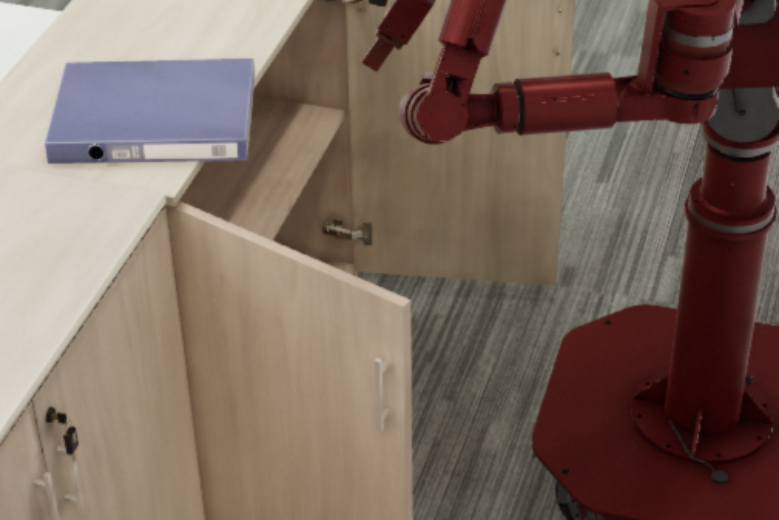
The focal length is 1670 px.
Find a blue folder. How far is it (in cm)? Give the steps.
Location: (96, 127)
Edge pixels: (52, 112), (251, 109)
Apparent size = √((251 − 52)² + (112 − 109)²) = 199 px
Physical size ≈ 31.8 cm
Distance from the camera = focal length × physical size ÷ apparent size = 1670 × 31.8 ÷ 199 = 266.9 cm
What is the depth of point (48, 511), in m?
2.33
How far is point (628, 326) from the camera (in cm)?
320.7
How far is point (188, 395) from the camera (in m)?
2.79
